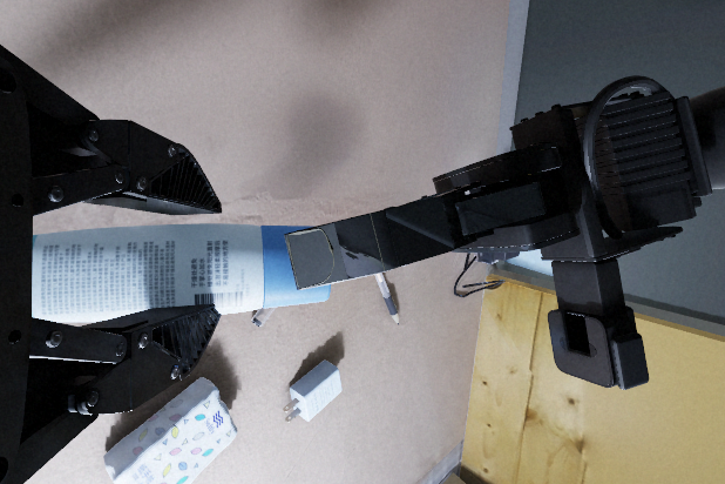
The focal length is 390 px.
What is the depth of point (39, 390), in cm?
9.9
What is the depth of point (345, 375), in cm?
44.2
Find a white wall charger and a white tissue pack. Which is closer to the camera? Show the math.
White wall charger: at (306, 394), depth ≈ 36.6 cm
White tissue pack: at (147, 461), depth ≈ 25.8 cm
Depths: 25.8 < 36.6
Answer: white tissue pack
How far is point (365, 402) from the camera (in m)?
0.480
